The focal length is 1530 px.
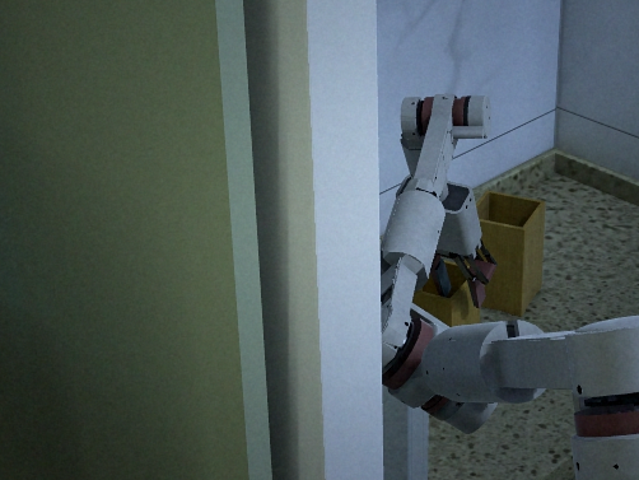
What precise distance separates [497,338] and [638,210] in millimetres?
1183

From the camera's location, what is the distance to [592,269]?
218.9 centimetres

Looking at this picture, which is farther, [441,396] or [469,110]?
[469,110]

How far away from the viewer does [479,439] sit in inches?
73.00

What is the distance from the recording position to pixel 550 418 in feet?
6.190

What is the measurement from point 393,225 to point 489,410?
21.0cm

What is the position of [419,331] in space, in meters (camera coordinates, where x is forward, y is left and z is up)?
(1.383, -0.091, -0.083)

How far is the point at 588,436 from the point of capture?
101.8cm

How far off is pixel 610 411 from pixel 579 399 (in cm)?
6.5

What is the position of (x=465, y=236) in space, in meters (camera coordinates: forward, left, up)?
(1.762, -0.168, 0.004)

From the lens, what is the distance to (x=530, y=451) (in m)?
1.831

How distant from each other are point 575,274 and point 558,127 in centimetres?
34.0

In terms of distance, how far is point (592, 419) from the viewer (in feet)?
3.325

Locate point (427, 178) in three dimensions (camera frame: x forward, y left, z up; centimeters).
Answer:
(154.9, -10.9, 6.2)

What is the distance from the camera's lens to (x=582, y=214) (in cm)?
232.9

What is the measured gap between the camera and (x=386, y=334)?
53.80 inches

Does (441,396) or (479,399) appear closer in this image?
(479,399)

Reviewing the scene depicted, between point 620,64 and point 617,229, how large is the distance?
249 mm

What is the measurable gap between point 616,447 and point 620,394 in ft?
0.115

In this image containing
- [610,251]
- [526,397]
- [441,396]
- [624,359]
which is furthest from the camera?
[610,251]

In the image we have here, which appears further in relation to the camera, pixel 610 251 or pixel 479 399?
pixel 610 251

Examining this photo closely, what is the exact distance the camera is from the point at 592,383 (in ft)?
3.324

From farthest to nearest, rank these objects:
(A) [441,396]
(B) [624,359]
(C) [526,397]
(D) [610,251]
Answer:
(D) [610,251] > (A) [441,396] > (C) [526,397] > (B) [624,359]
